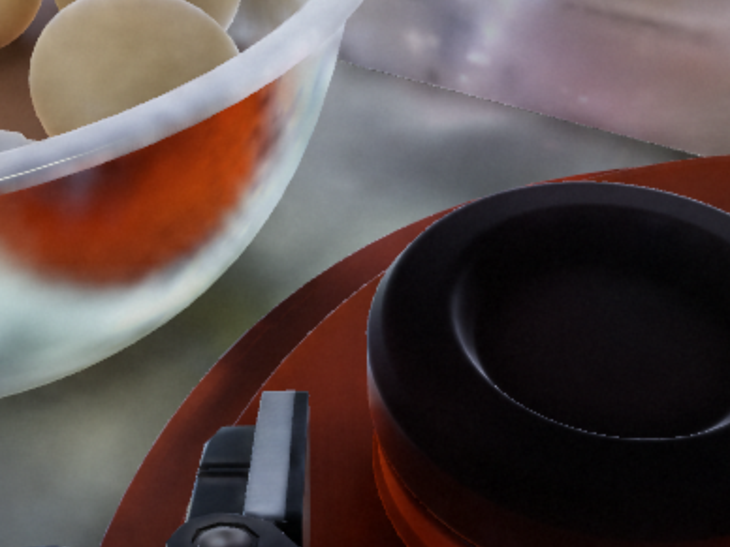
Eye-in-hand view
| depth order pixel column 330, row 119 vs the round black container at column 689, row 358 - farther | pixel column 330, row 119 |
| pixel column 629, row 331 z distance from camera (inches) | 6.2 |
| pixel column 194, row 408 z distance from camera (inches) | 7.5 |
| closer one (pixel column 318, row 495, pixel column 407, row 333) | pixel column 407, row 333 |
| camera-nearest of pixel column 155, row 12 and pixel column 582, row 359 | pixel column 582, row 359 |
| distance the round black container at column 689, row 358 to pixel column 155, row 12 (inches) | 4.3 |
